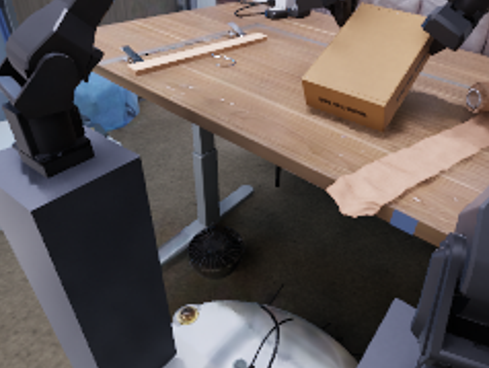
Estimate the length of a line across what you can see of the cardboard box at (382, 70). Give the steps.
True size ≈ 15.4 cm
Edges: (333, 40), (410, 88)
Size in the image = √((410 − 333)² + (88 − 40)²) = 91 px
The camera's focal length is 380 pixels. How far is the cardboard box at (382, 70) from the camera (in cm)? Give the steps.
Distance = focal length × true size ÷ size in the image = 380 × 15.4 ÷ 91 = 64.3 cm
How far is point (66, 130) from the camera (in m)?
0.451
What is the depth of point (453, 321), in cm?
23.6
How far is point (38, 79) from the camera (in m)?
0.390
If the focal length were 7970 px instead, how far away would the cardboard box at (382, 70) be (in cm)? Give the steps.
Distance = focal length × true size ÷ size in the image = 7970 × 15.4 ÷ 91 = 1348.8 cm
